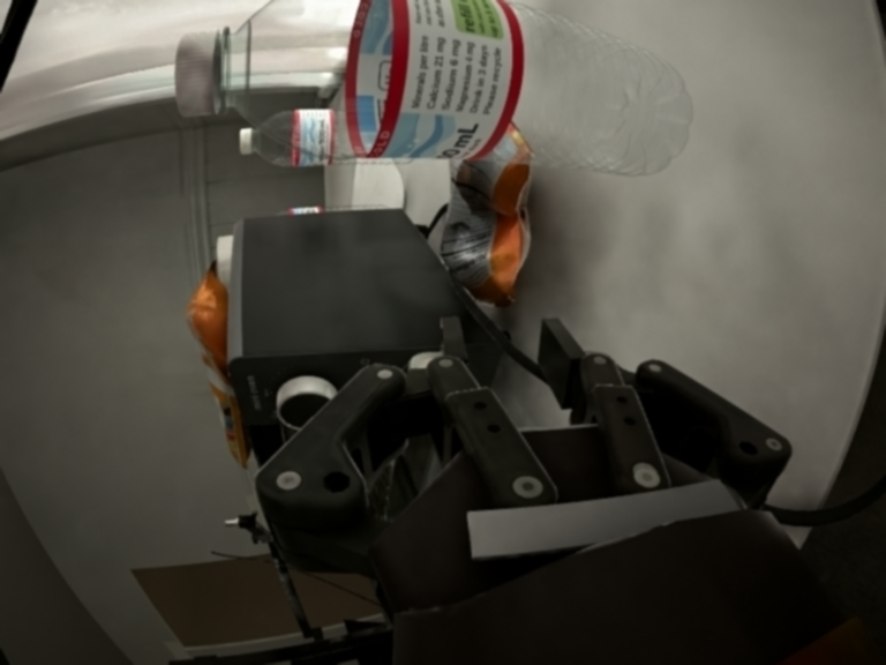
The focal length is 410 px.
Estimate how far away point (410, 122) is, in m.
0.104
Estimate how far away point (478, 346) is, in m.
0.278
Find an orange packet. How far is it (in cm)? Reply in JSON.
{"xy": [481, 236], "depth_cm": 25.0}
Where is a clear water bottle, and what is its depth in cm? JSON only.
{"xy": [402, 107], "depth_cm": 9.9}
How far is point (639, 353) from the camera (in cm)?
19.9
